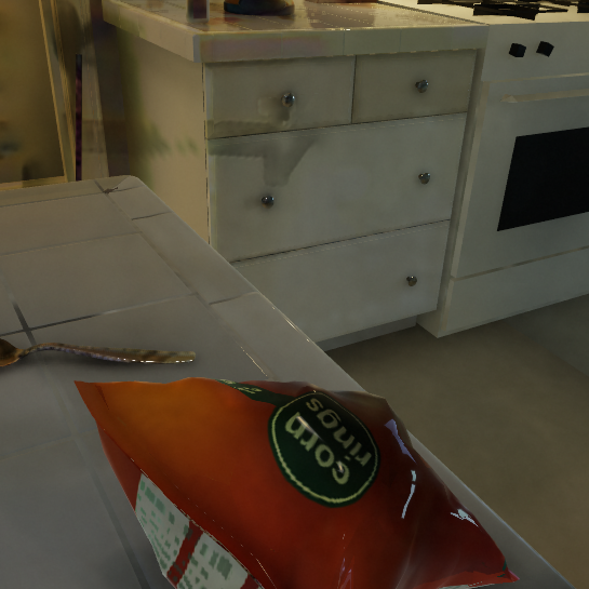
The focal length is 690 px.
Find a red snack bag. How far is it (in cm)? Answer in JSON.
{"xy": [311, 547], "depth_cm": 19.5}
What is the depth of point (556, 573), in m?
0.276
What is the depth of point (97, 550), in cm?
27.5
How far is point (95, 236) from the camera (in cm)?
53.0
